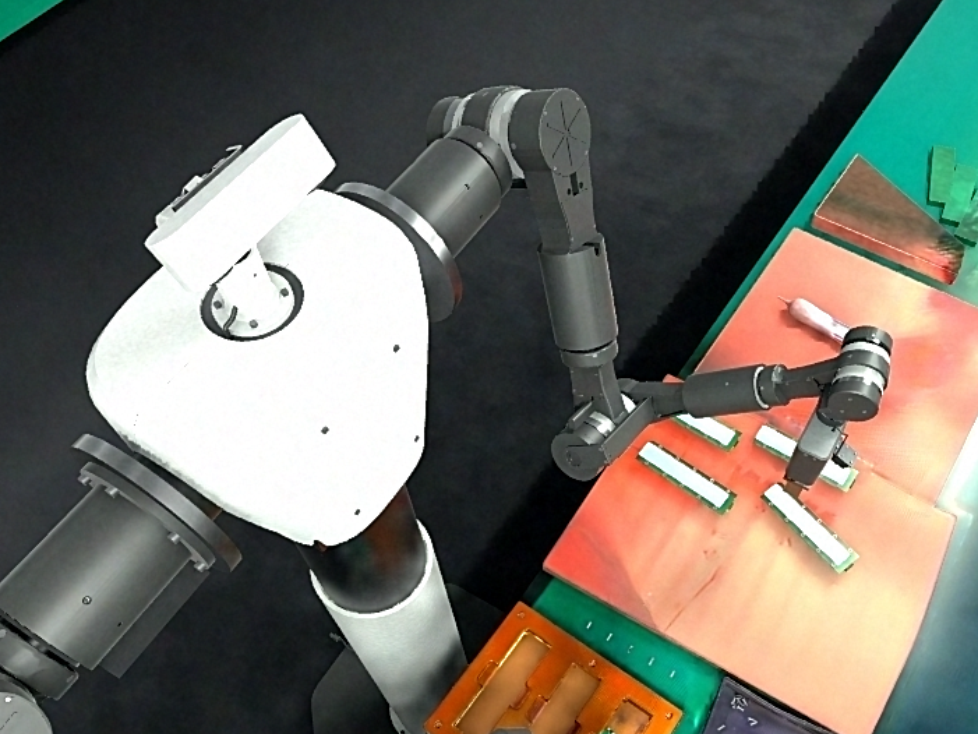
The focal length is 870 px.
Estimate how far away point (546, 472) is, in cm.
228.7
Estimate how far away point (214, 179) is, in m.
0.64
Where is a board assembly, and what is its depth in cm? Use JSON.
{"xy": [836, 558], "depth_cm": 129.5}
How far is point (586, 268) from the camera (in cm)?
102.9
